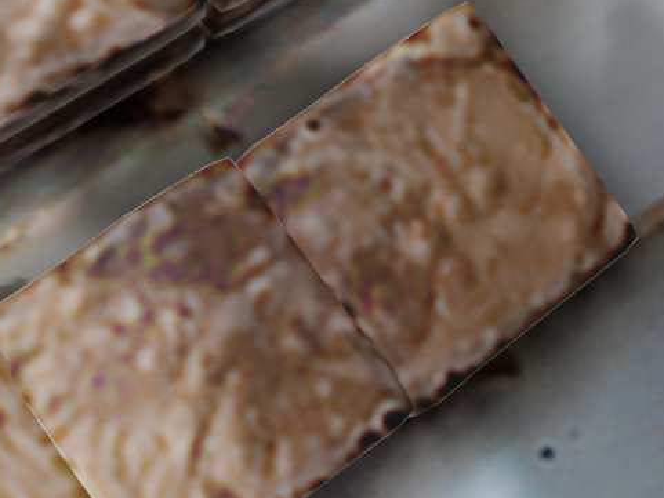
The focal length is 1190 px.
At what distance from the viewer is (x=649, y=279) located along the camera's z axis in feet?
0.820

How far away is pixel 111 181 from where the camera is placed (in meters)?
0.236

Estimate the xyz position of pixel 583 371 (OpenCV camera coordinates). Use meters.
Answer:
(0.052, 0.025, 0.244)

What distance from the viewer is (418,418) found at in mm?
237

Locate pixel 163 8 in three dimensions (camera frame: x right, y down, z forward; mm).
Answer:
(-30, -43, 216)

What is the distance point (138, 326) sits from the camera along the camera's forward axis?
8.14 inches

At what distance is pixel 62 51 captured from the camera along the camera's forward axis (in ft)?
0.696

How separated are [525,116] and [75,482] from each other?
0.104 m

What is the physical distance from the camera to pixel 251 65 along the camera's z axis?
9.63 inches

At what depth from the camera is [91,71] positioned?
0.701ft

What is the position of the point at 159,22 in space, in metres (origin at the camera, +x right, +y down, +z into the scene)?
(-0.031, -0.041, 0.216)

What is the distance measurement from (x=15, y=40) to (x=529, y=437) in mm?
124

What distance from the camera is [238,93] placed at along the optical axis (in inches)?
9.57

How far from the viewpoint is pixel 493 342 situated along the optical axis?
8.52 inches
